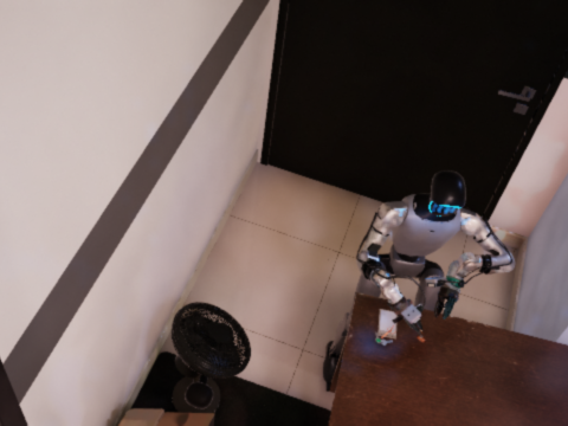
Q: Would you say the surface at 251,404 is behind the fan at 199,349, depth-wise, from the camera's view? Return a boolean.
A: True
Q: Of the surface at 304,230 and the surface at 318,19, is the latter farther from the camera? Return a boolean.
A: False
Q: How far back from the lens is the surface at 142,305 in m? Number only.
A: 2.85
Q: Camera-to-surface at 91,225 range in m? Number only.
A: 2.07
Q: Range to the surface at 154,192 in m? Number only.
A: 2.53
